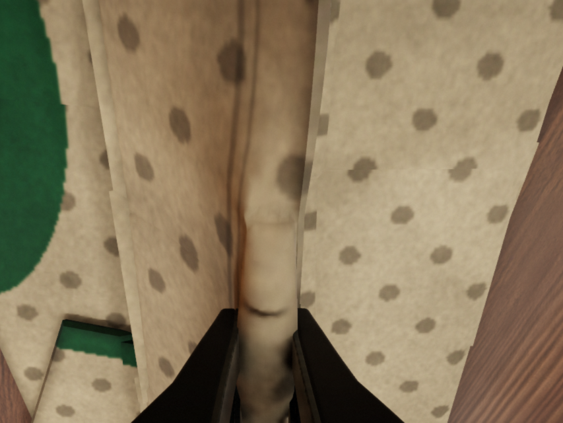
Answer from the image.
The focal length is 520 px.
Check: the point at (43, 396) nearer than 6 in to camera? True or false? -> false
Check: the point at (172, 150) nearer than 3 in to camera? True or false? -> false
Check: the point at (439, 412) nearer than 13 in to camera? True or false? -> true
